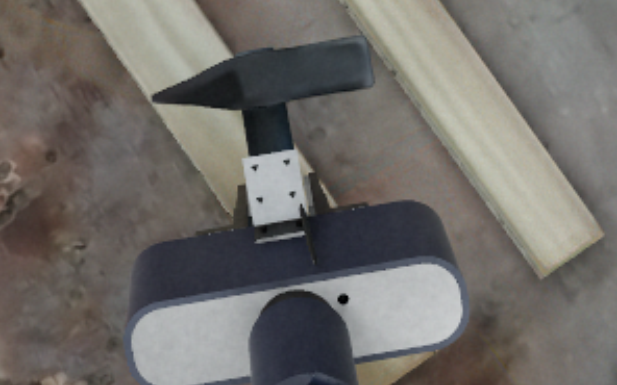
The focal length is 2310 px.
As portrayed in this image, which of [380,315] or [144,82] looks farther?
[144,82]

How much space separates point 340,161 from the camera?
1.364 meters

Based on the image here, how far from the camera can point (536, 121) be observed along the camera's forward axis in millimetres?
1367

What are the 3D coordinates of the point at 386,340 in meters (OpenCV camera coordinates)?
(0.037, 0.069, 1.078)

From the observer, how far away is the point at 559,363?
135.1 cm

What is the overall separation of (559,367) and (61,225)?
30.4cm

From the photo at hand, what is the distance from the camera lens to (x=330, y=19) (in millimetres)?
1374

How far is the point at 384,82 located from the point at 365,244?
294mm

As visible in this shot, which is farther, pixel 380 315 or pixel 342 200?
pixel 342 200

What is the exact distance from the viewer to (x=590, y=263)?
4.453 feet

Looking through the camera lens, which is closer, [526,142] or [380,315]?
[380,315]

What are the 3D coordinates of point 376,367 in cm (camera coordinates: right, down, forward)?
(3.9, 10.1, 133.4)

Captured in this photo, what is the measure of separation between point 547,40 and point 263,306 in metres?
0.374

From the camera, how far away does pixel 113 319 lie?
135.4cm

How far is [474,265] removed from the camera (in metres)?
1.357

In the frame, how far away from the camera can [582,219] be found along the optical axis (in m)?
1.339

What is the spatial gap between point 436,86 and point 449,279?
0.976 ft

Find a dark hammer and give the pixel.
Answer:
[244, 84]
